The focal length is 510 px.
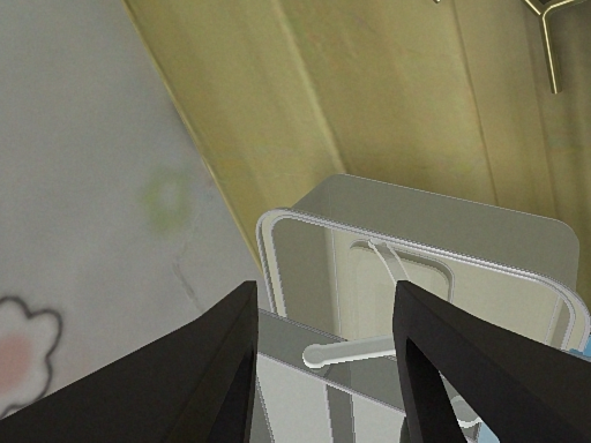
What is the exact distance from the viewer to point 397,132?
0.881ft

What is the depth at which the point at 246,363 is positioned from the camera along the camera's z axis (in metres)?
0.11

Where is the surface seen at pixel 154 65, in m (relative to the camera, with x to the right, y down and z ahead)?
(-0.093, -0.103, 0.334)

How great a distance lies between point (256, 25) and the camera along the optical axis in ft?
0.90

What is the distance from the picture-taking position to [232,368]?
0.08 metres

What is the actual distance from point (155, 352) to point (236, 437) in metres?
0.04

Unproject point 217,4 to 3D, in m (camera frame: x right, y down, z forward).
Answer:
(-0.043, -0.120, 0.280)

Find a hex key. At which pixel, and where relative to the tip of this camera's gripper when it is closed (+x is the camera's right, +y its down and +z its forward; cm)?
(553, 75), offset (9.9, -8.0, 8.5)

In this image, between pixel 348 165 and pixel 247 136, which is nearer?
pixel 348 165

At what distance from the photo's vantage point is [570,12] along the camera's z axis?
19.8cm

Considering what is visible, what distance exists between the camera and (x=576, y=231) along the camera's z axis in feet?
0.82

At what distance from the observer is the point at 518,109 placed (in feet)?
0.75

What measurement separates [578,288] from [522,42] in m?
0.14

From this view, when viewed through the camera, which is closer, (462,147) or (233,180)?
(462,147)

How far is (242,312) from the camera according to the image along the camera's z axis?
0.308 feet

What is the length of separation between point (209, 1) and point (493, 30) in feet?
0.50

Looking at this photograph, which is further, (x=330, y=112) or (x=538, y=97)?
(x=330, y=112)

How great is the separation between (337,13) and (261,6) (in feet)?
0.15
